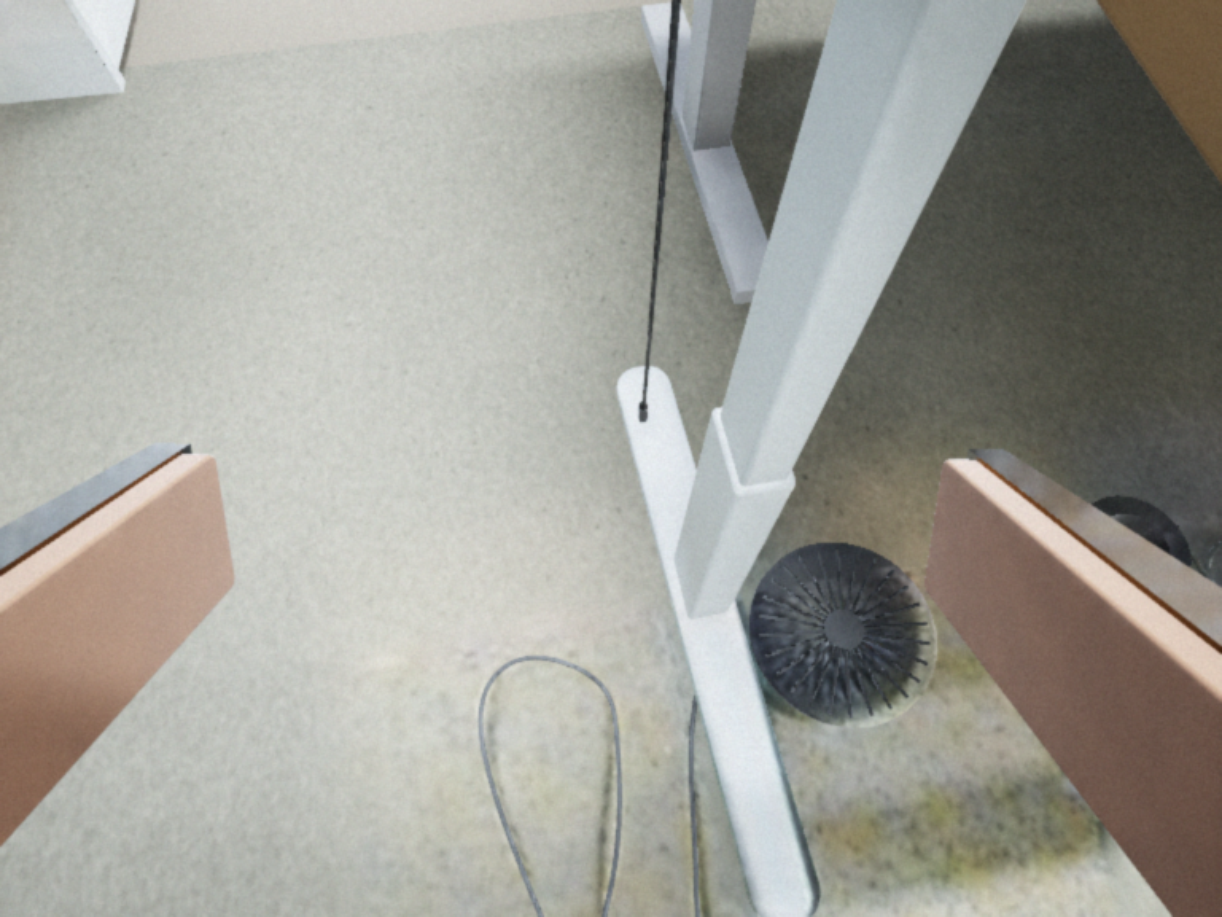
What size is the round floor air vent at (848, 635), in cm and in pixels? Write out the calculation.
Actual size ≈ 21.9 cm
Opposite edges: (749, 635), (937, 635)
Size in pixels = 937 - 749 = 188 px
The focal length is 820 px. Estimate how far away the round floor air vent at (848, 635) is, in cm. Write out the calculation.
Depth = focal length · actual size / size in pixels = 820 · 21.9 / 188 = 95.5 cm
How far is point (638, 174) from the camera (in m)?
1.302
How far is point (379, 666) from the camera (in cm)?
95.1
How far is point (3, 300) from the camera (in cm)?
117.9
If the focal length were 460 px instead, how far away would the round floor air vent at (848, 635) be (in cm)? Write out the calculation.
Depth = focal length · actual size / size in pixels = 460 · 21.9 / 188 = 53.6 cm
